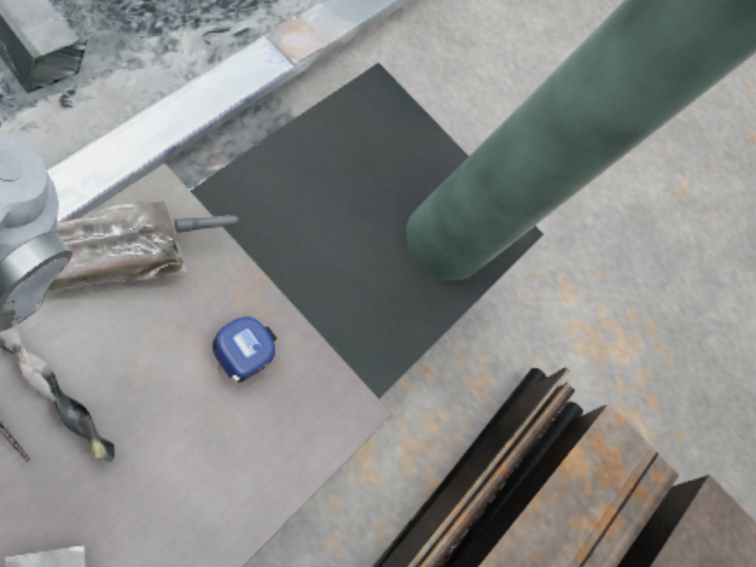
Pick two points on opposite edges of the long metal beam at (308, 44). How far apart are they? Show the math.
Actual span ~ 8.1 cm
Endpoints: (292, 17), (318, 60)
Span in pixels = sqrt((318 - 292)**2 + (60 - 17)**2) = 50 px
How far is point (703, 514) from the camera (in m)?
1.24
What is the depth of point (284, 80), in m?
1.46
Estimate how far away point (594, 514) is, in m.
1.16
